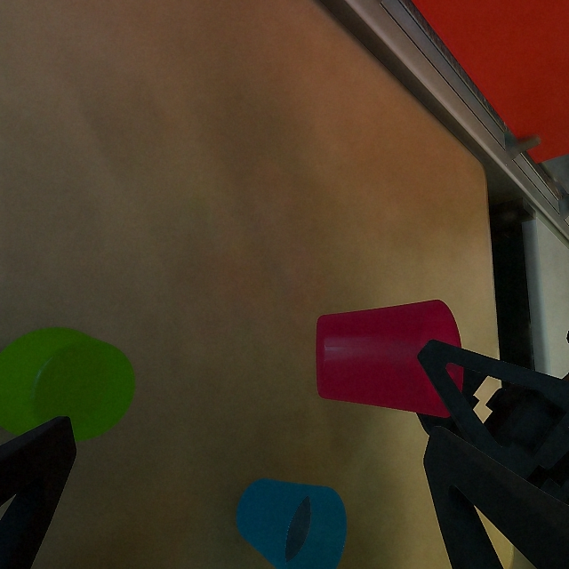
The distance from the camera to the blue cup at 284,519 comes out to 311mm.
The distance from the camera to the surface at 456,396 comes out to 211mm.
The distance from the camera to the surface at 432,381 comes out to 217mm.
The distance from the camera to the surface at 511,370 comes out to 208mm.
The distance from the camera to the surface at 49,428 comes out to 92mm.
The distance from the camera to the surface at 481,371 comes out to 212mm.
From where the picture was taken, the surface at 476,399 is about 295mm away.
